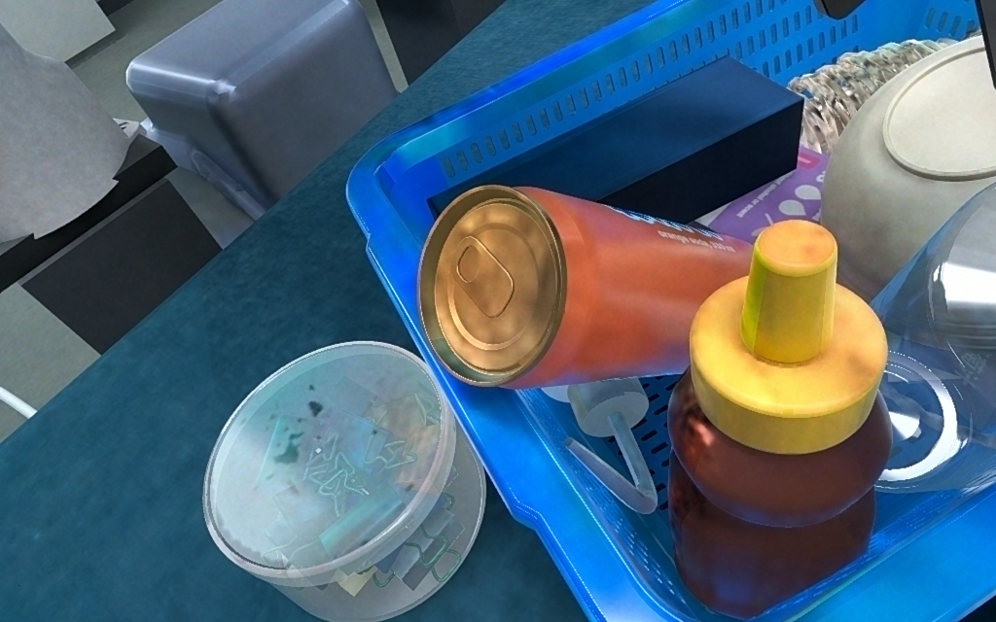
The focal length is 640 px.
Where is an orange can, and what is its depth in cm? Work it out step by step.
Position in the image: (528, 321)
Edge pixels: (554, 386), (600, 204)
Size in the image = √((600 - 554)² + (386 - 204)²) = 188 px
True size ≈ 5.2 cm
Distance from the camera = focal length × true size / size in the image = 640 × 5.2 / 188 = 17.7 cm
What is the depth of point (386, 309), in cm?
38.2
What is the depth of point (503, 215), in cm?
16.9
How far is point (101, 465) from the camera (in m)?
0.357
